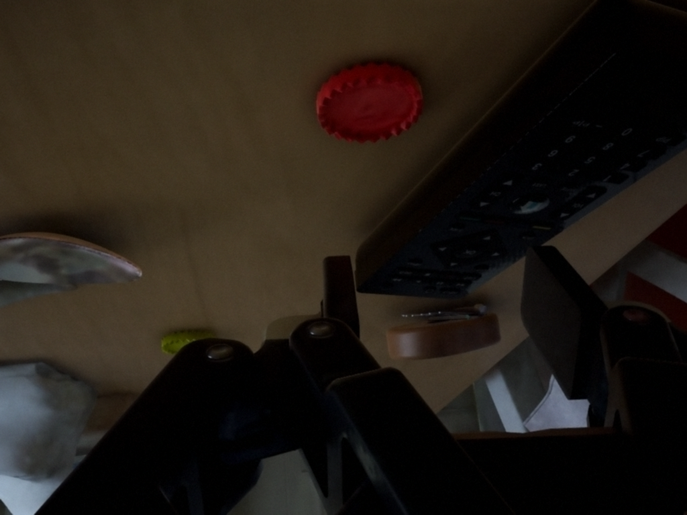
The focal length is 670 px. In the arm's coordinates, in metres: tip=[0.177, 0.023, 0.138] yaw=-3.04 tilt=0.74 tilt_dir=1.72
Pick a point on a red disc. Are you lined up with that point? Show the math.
Red disc: at (362, 99)
Spot straight below the gripper: (405, 90)
Gap right in the image ~ -0.012 m
Gap up in the image ~ -0.003 m
Image right, in the arm's axes = (cos(yaw), sin(yaw)) = (cos(-3.04), sin(-3.04)) = (-0.995, -0.101)
Image up, in the arm's axes = (-sin(yaw), cos(yaw)) = (0.101, -0.995)
Move = gap right * image right + gap up * image up = -0.012 * (-0.995, -0.101) + (-0.003) * (0.101, -0.995) = (0.012, 0.004) m
Goal = tip + move = (0.177, 0.023) + (0.012, 0.004) = (0.189, 0.027) m
Length of the move = sqrt(0.012**2 + 0.004**2) = 0.013 m
Lined up (within 0.02 m)? 0.013 < 0.02, so yes
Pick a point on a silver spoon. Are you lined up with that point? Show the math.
Silver spoon: at (33, 253)
Spot straight below the gripper: (405, 90)
Gap right in the image ~ -0.145 m
Gap up in the image ~ -0.095 m
Image right, in the arm's axes = (cos(yaw), sin(yaw)) = (cos(-3.04), sin(-3.04)) = (-0.995, -0.101)
Image up, in the arm's axes = (-sin(yaw), cos(yaw)) = (0.101, -0.995)
Move = gap right * image right + gap up * image up = -0.145 * (-0.995, -0.101) + (-0.095) * (0.101, -0.995) = (0.135, 0.109) m
Goal = tip + move = (0.177, 0.023) + (0.135, 0.109) = (0.312, 0.132) m
Length of the move = sqrt(0.135**2 + 0.109**2) = 0.174 m
Lined up (within 0.02 m)? 0.174 >= 0.02, so no
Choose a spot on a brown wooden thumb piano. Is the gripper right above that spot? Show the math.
Brown wooden thumb piano: at (443, 334)
Spot straight below the gripper: (405, 90)
Gap right in the image ~ 0.037 m
Gap up in the image ~ -0.185 m
Image right, in the arm's axes = (cos(yaw), sin(yaw)) = (cos(-3.04), sin(-3.04)) = (-0.995, -0.101)
Image up, in the arm's axes = (-sin(yaw), cos(yaw)) = (0.101, -0.995)
Move = gap right * image right + gap up * image up = 0.037 * (-0.995, -0.101) + (-0.185) * (0.101, -0.995) = (-0.056, 0.180) m
Goal = tip + move = (0.177, 0.023) + (-0.056, 0.180) = (0.121, 0.203) m
Length of the move = sqrt((-0.056)**2 + 0.180**2) = 0.189 m
Lined up (within 0.02 m)? 0.189 >= 0.02, so no
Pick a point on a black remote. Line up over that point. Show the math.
Black remote: at (608, 85)
Spot straight below the gripper: (405, 90)
Gap right in the image ~ 0.047 m
Gap up in the image ~ 0.024 m
Image right, in the arm's axes = (cos(yaw), sin(yaw)) = (cos(-3.04), sin(-3.04)) = (-0.995, -0.101)
Image up, in the arm's axes = (-sin(yaw), cos(yaw)) = (0.101, -0.995)
Move = gap right * image right + gap up * image up = 0.047 * (-0.995, -0.101) + 0.024 * (0.101, -0.995) = (-0.044, -0.029) m
Goal = tip + move = (0.177, 0.023) + (-0.044, -0.029) = (0.133, -0.006) m
Length of the move = sqrt((-0.044)**2 + (-0.029)**2) = 0.053 m
Lined up before moving (within 0.02 m)? 0.053 >= 0.02, so no
